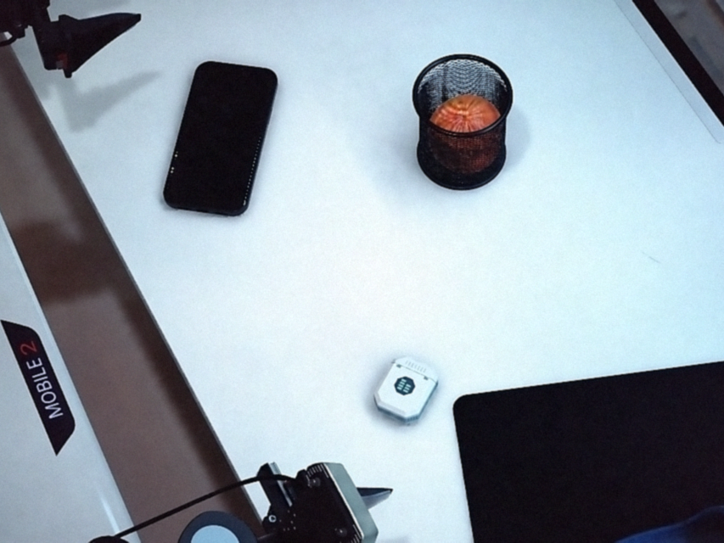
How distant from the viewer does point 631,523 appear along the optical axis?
174.1cm

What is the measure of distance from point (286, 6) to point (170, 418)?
2.555 ft

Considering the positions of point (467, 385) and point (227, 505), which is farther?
point (227, 505)

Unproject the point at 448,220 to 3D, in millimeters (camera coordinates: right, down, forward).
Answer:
(80, -48, 1901)

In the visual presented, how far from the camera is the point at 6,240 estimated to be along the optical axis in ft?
6.275

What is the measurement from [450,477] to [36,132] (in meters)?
1.274

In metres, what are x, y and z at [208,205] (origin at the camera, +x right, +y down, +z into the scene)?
(-0.143, -0.061, 1.908)

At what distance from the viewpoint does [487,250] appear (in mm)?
1883

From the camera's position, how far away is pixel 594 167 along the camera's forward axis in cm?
192.2

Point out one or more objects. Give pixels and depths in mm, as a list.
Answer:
- black mesh pen holder (463, 182): 1908 mm
- smartphone (201, 180): 1921 mm
- white case (412, 380): 1796 mm

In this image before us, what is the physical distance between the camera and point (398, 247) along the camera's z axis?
188.9 centimetres

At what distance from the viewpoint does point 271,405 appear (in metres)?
1.815

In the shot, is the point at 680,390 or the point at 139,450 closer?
the point at 680,390

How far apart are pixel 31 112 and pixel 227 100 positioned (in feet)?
3.229

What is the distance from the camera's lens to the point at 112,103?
198.3 centimetres

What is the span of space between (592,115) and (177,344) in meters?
0.454

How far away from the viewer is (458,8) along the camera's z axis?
202.0cm

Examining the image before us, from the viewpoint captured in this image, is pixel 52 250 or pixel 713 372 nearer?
pixel 713 372
